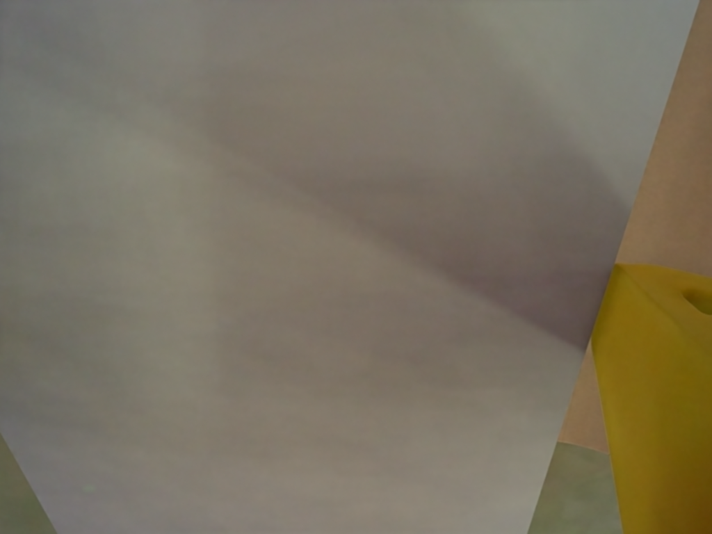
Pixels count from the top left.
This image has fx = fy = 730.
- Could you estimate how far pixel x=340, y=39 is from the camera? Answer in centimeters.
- It's roughly 6.8 centimeters from the lens.
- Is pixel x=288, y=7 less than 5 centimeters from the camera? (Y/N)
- N.
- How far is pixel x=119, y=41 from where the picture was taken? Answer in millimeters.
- I'd say 68 millimeters.
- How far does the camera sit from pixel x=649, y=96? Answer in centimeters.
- Maybe 7.2 centimeters.
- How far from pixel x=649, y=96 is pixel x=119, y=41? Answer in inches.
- Close to 2.0 inches.
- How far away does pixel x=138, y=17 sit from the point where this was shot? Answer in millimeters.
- 67 millimeters.
